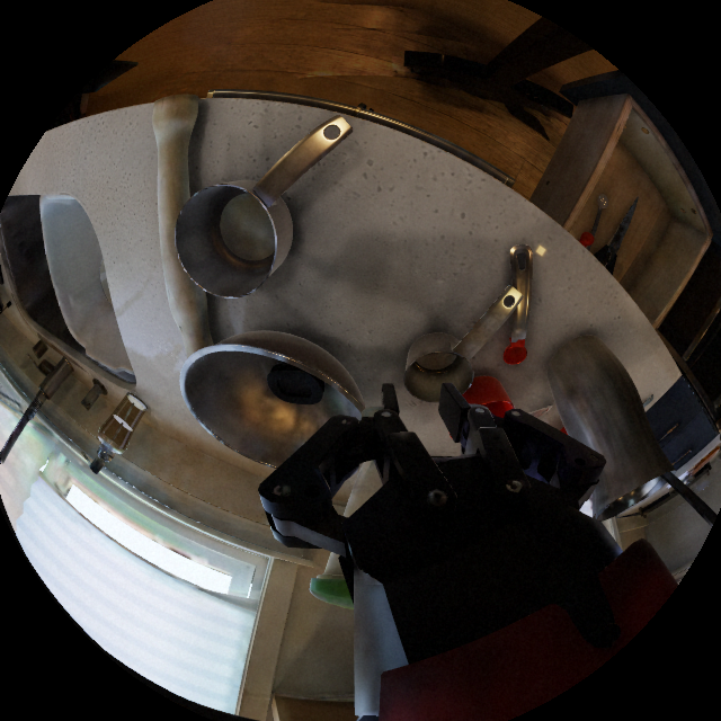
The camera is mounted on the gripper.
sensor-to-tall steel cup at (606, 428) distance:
5.5 inches
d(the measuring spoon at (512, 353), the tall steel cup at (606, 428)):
4.6 inches
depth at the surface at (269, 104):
4.7 inches
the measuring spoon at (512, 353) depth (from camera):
9.1 inches
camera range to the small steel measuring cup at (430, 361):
10.0 inches
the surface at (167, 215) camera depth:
5.9 inches
